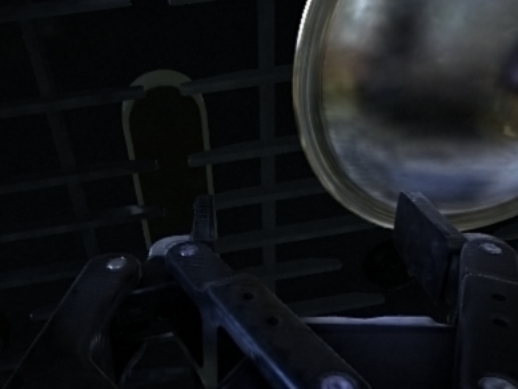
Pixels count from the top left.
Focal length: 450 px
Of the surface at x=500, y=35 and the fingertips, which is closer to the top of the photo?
The surface at x=500, y=35 is closer to the top edge than the fingertips.
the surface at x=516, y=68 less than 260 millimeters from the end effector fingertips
Yes.
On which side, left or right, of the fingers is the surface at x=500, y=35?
It's right for the surface at x=500, y=35.
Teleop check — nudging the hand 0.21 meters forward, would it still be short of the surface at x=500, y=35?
No.
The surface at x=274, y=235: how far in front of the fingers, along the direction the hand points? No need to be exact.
19 centimeters forward.
